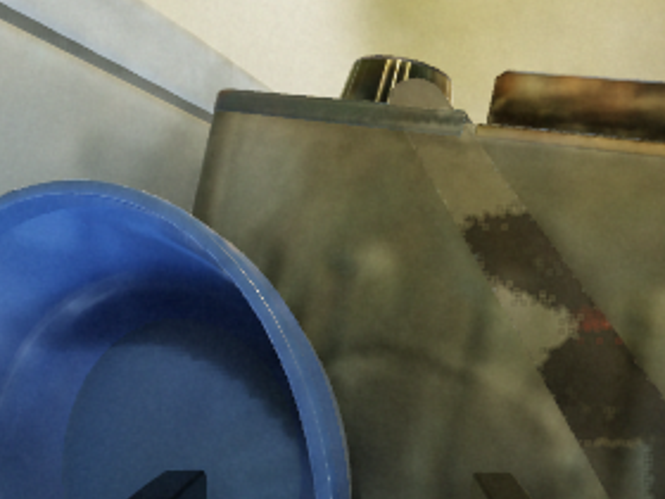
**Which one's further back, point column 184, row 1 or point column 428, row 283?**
point column 184, row 1

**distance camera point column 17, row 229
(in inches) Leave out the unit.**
5.2

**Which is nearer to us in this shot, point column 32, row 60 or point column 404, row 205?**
point column 404, row 205

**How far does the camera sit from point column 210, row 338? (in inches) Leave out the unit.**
5.7

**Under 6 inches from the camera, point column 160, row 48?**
Nope.

